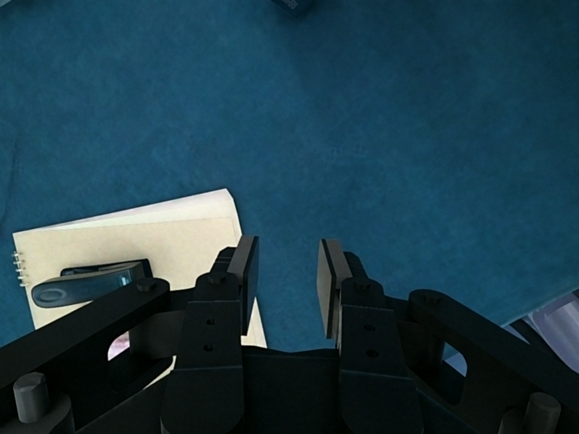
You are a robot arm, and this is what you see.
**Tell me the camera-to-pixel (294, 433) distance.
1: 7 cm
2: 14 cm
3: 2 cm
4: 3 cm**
1: 7 cm

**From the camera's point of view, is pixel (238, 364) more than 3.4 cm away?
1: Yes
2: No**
1: Yes

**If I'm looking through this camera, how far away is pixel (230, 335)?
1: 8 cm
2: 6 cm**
1: 8 cm

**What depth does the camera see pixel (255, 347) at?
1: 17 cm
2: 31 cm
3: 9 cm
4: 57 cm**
3: 9 cm

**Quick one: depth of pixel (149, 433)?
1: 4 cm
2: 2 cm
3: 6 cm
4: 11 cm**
3: 6 cm

